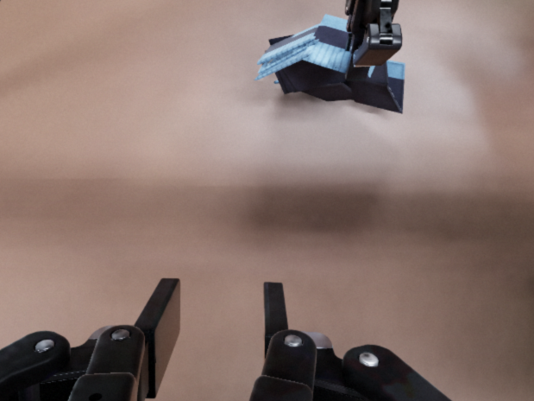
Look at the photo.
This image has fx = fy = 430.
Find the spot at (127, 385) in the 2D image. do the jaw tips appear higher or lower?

higher

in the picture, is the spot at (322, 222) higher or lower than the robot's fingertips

higher

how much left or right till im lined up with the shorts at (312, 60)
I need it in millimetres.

right by 68 mm

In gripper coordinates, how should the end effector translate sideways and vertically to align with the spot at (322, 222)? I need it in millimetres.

right by 93 mm; down by 88 mm

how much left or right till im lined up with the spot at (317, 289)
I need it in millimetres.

right by 81 mm

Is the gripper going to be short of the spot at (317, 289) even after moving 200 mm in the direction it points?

yes

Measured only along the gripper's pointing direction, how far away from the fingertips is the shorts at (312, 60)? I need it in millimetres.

332 mm

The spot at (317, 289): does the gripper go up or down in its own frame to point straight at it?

down

